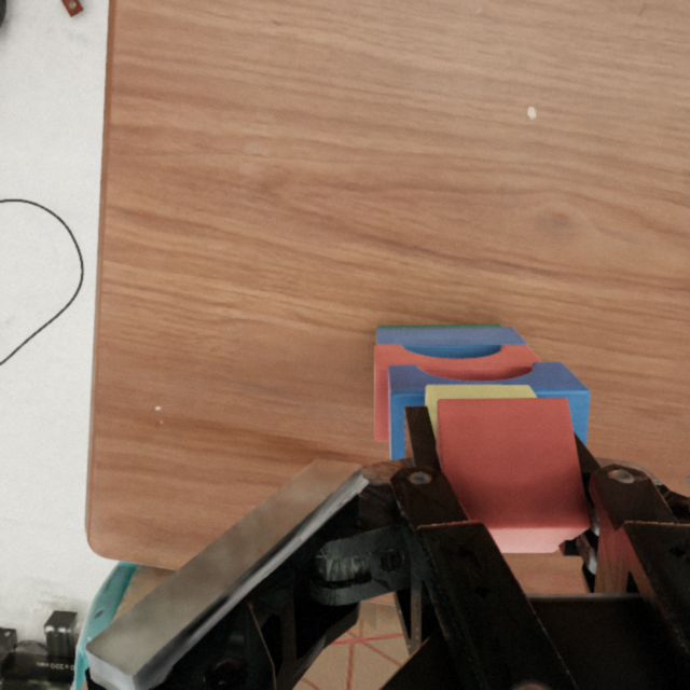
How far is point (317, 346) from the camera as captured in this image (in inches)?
12.12

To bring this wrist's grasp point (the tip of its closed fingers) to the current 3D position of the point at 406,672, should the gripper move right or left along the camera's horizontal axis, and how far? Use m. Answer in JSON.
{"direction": "left", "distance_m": 0.028}

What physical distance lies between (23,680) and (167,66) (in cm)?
132.3

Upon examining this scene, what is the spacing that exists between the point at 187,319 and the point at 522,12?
0.204 metres

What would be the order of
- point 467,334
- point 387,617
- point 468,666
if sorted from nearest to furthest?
point 468,666 < point 467,334 < point 387,617

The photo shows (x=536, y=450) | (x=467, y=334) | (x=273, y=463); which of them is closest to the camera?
(x=536, y=450)

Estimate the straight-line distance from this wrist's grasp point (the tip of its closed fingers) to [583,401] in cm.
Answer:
4.0

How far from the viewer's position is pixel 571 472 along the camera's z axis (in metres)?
0.130

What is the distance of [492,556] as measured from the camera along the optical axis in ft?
0.305

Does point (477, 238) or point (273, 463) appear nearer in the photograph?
point (477, 238)

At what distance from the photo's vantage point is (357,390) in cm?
31.3

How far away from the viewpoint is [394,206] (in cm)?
28.8

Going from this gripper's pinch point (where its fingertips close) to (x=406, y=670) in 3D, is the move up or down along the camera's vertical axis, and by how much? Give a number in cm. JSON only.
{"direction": "down", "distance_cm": 1.8}

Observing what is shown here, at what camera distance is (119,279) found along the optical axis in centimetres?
30.2

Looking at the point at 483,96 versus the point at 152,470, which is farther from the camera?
the point at 152,470

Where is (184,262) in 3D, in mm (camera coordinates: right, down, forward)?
(-77, -40, 299)

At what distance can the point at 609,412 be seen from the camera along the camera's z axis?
311mm

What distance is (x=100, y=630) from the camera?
1.107 feet

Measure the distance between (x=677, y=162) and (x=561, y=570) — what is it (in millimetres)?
215

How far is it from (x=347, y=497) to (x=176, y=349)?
21.4cm

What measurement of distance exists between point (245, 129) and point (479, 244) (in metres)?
0.119

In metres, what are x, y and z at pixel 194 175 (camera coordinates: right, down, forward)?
(-0.069, -0.078, 0.288)

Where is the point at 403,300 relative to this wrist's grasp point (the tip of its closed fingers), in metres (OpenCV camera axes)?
(-0.008, -0.047, 0.130)

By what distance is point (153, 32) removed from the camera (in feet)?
0.892

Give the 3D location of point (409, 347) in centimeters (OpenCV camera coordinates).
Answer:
(2.5, 0.1, 24.5)

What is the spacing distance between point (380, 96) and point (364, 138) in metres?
0.019
